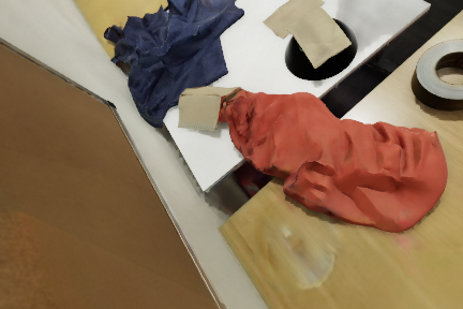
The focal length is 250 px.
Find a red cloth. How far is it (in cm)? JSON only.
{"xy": [340, 165], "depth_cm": 50.8}
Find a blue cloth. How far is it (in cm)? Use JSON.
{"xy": [149, 52], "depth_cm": 90.7}
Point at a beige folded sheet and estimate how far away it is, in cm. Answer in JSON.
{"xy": [206, 116], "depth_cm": 71.9}
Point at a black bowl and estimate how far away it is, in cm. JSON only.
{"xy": [294, 60], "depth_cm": 67.6}
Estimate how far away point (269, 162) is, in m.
0.601
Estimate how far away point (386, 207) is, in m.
0.484
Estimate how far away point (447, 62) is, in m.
0.545
